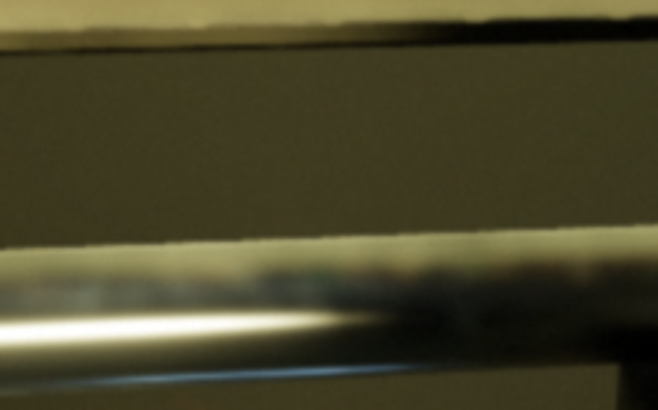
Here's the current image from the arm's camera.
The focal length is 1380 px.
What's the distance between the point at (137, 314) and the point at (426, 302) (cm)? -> 3.0 cm.
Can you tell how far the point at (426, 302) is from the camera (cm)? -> 14.6 cm.
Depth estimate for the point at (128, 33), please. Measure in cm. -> 29.8 cm.
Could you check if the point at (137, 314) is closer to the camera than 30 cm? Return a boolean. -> True
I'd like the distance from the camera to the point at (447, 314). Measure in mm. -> 146 mm.
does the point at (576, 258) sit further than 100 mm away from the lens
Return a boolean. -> True
